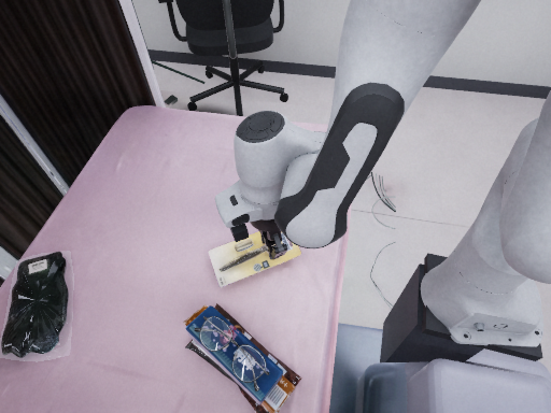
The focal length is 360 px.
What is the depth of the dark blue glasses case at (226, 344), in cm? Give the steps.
Actual size ~ 16.5 cm
Edges: (197, 316), (272, 389)
Size in pixels = sqrt((272 - 197)**2 + (389 - 316)**2) = 105 px
Depth = focal length * actual size / size in pixels = 360 * 16.5 / 105 = 56.6 cm
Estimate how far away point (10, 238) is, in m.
1.05
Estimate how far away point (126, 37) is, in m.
1.06
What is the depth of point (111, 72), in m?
1.14
